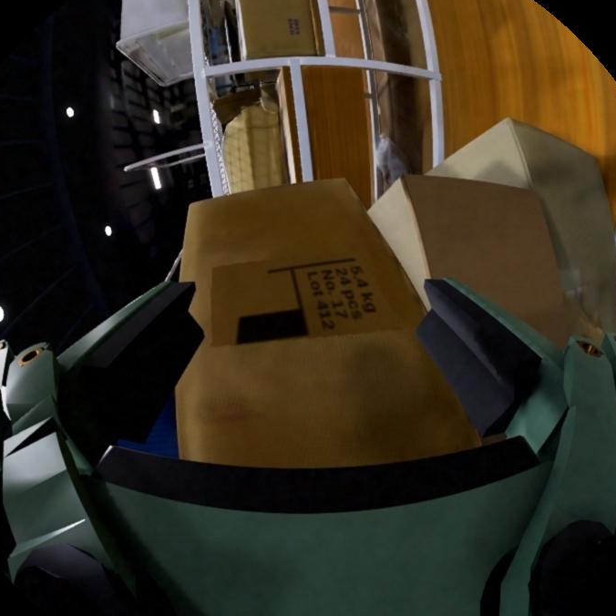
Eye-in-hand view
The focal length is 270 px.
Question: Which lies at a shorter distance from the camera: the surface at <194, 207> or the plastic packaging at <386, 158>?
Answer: the surface at <194, 207>

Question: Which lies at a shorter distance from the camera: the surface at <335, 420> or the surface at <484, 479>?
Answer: the surface at <484, 479>

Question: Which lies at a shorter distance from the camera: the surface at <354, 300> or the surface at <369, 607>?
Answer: the surface at <369, 607>

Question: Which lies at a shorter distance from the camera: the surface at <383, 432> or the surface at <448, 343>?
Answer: the surface at <448, 343>

